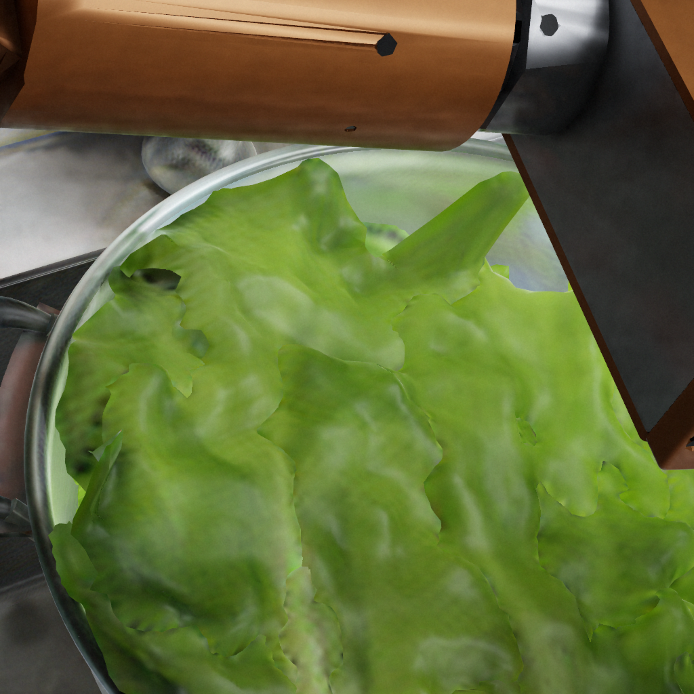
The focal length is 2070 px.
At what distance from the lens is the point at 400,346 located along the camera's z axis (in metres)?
0.656

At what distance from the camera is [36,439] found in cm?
61.0

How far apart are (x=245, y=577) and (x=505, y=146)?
0.208 m

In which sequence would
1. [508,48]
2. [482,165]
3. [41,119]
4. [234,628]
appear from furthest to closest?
[482,165]
[234,628]
[508,48]
[41,119]

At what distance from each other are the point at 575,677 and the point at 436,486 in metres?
0.069

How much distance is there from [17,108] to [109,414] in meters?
0.308

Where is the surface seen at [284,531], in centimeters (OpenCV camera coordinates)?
(-1.8, 5.3, 59.6)

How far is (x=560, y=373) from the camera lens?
655mm

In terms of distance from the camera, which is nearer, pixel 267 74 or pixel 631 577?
pixel 267 74

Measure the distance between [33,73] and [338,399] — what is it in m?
0.334

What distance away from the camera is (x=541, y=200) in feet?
1.182

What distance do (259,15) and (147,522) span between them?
11.64 inches

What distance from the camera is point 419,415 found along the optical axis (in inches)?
24.69

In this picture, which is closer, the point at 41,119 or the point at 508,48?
the point at 41,119

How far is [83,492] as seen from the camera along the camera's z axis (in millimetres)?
616

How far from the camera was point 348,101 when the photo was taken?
0.323 meters

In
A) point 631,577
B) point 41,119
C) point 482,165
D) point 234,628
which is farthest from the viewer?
point 482,165

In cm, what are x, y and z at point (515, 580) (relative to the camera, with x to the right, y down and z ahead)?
(5.0, 6.9, 61.3)

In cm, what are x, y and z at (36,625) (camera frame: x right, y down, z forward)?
(-13.7, 12.3, 91.3)

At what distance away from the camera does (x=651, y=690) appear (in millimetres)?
602

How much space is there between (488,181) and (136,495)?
149 mm

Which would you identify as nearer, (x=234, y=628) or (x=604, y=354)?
(x=604, y=354)

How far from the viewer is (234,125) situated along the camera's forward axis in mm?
321
